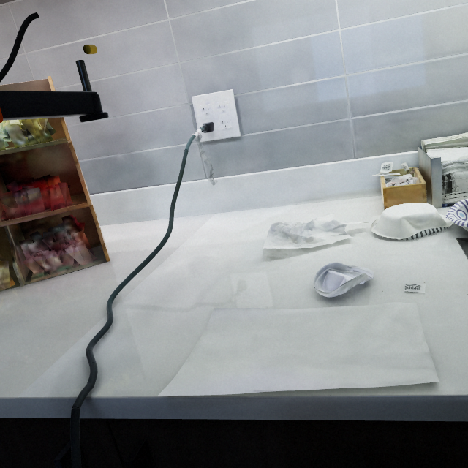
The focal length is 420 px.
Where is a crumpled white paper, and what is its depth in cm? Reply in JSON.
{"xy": [287, 233], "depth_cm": 86.0}
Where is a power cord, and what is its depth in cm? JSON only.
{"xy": [101, 333], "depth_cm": 60.4}
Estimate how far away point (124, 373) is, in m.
0.514
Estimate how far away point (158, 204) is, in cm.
121.3
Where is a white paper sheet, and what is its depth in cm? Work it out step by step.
Pixel: (225, 361)
Endpoints: (191, 352), (427, 344)
Size in the image = √((427 - 191)² + (352 - 344)²) = 236 px
Physical size ≈ 28.0 cm
Distance = focal length × physical size / size in the image = 420 × 28.0 / 236 = 49.8 cm
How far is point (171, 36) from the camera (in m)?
1.061
